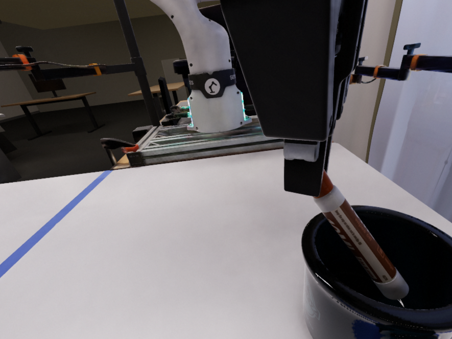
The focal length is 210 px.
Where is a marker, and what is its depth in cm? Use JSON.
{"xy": [336, 215], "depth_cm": 13.5}
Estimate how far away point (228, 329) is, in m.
0.20
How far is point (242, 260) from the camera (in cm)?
26.7
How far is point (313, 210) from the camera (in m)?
0.34
